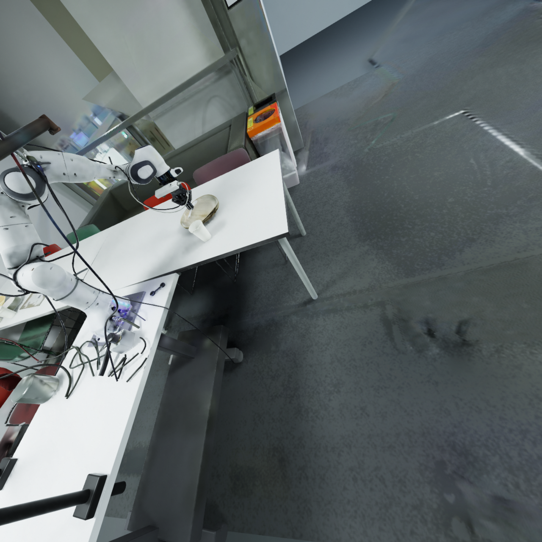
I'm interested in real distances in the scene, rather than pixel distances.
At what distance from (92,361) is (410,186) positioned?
2310mm

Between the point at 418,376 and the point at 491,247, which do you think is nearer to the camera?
the point at 418,376

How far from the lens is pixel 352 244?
65.16 inches

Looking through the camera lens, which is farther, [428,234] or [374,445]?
[428,234]

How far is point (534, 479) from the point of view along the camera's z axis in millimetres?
800

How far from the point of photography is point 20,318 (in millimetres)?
1595

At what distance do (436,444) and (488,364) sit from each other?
435mm

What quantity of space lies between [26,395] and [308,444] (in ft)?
4.186

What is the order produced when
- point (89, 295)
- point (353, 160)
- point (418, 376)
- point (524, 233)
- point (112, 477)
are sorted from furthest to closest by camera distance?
point (353, 160)
point (524, 233)
point (418, 376)
point (89, 295)
point (112, 477)

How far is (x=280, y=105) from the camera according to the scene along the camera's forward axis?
2326 mm

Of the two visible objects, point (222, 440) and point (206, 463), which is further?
point (222, 440)

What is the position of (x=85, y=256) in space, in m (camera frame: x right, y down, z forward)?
(-1.468, -0.112, 1.726)

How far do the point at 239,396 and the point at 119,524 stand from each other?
3.219 feet

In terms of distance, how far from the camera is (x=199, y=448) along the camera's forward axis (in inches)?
43.92

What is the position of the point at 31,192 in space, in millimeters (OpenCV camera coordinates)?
(-810, -264, 737)

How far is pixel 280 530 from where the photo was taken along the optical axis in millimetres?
996

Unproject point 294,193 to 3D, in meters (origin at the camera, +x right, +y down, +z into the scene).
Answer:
(0.245, -0.811, 2.278)

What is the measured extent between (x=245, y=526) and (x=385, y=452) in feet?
2.509

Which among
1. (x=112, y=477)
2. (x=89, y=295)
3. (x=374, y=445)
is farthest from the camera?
(x=374, y=445)

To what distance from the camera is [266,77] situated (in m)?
2.140

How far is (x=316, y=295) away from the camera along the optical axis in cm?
151.7

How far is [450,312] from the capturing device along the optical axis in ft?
3.859

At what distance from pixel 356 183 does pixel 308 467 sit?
207.6 cm
